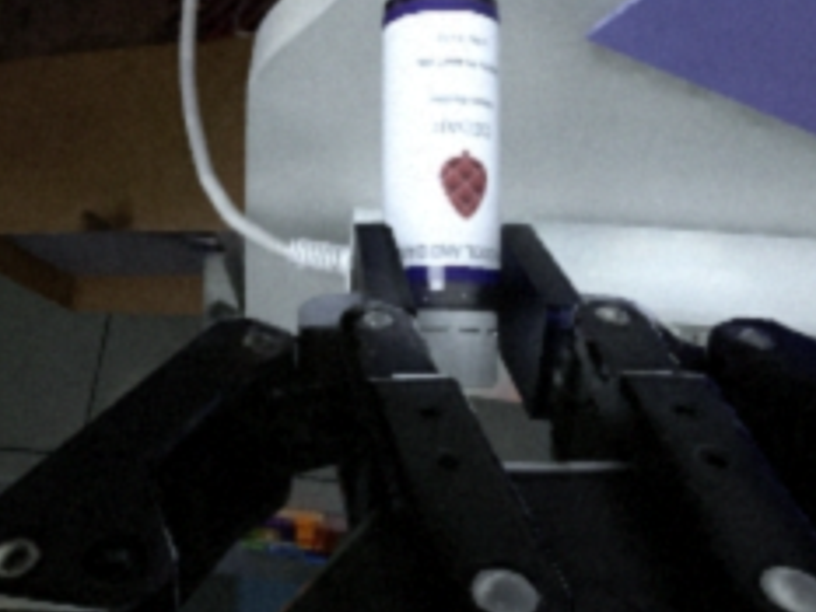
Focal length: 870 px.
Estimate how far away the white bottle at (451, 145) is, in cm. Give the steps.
True size ~ 2.2 cm
Opposite edges: (381, 145), (499, 145)
Size in the image = 499 - 381 = 118 px
Distance from the camera = focal length * true size / size in the image = 870 * 2.2 / 118 = 16.2 cm
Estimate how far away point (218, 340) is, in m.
0.12
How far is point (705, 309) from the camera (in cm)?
35.5
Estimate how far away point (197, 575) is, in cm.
11.4
